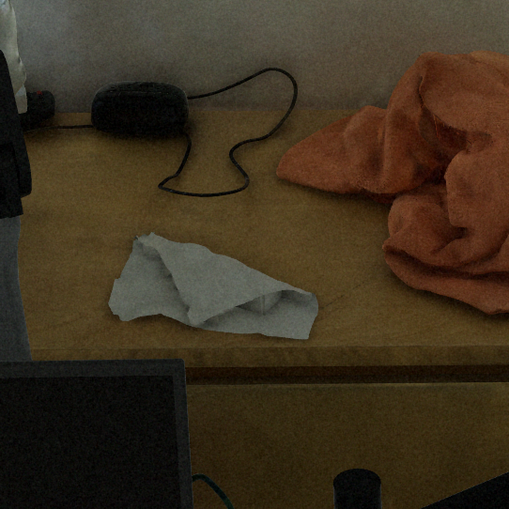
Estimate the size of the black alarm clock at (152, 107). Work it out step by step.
True size ≈ 10.7 cm
Endpoints: (91, 107), (188, 107)
Size in the image = 188 − 91 = 97 px
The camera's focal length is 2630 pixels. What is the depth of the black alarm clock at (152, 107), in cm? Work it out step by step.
Depth = focal length × true size / size in the image = 2630 × 10.7 / 97 = 290.1 cm
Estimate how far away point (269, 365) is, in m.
2.537
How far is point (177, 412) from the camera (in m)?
1.795
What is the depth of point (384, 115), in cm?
278.9
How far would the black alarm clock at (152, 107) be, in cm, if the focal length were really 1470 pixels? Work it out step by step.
Depth = focal length × true size / size in the image = 1470 × 10.7 / 97 = 162.2 cm
